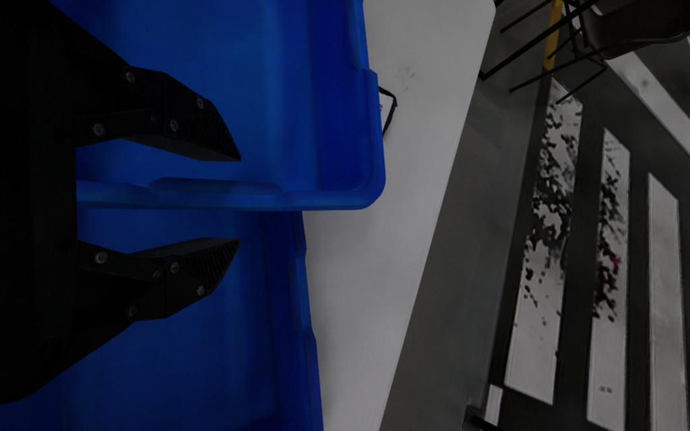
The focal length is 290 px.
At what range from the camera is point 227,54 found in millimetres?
270

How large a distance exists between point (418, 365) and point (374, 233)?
1.104m

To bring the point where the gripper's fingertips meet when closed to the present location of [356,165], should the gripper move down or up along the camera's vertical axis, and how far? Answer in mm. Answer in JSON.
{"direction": "up", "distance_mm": 31}

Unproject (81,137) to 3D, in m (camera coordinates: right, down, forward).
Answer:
(-0.073, -0.022, 0.081)

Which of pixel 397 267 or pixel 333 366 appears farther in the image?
pixel 397 267

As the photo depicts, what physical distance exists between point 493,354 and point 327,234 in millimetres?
1509

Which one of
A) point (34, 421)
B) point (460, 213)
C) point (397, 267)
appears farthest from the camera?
point (460, 213)

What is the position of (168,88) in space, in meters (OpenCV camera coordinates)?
(-0.070, -0.051, 0.115)

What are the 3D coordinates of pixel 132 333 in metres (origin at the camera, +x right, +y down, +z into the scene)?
(-0.210, 0.117, 0.287)

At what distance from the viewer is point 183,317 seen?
308 mm

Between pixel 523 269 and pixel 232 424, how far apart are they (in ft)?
5.998

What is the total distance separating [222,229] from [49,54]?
295mm

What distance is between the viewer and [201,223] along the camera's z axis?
0.332 metres

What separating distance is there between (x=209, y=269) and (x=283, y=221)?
16.8cm

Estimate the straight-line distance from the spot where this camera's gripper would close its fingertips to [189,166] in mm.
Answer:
76

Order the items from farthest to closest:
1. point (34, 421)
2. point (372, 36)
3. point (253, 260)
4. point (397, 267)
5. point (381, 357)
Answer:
point (372, 36)
point (397, 267)
point (381, 357)
point (253, 260)
point (34, 421)

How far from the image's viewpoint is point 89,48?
0.291ft

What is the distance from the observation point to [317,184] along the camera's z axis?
28.4cm

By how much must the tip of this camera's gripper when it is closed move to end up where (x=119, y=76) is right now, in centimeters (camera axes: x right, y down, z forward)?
(0.5, -3.5, -9.4)

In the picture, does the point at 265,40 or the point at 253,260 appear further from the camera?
the point at 253,260

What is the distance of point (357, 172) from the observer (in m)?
0.239

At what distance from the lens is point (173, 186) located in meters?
0.169

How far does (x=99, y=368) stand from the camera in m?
0.272

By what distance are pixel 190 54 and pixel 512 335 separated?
1855 millimetres

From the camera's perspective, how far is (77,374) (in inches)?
10.43

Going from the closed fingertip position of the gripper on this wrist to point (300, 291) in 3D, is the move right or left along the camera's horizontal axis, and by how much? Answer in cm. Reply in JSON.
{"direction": "right", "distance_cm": 3.3}

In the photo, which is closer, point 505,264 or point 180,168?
point 180,168
